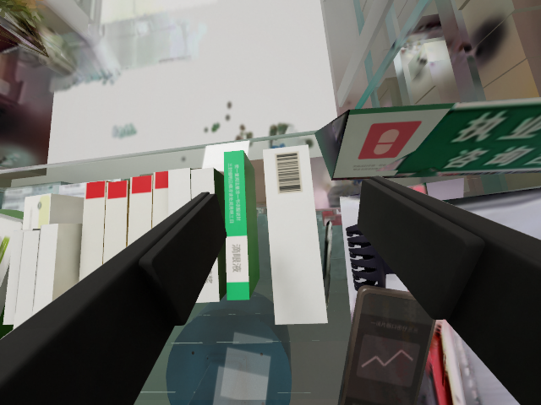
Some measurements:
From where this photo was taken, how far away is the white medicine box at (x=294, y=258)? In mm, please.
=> 122 mm
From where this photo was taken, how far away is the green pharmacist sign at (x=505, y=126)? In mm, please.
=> 147 mm
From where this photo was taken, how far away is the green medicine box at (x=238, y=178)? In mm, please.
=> 171 mm
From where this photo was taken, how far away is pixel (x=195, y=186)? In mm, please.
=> 167 mm
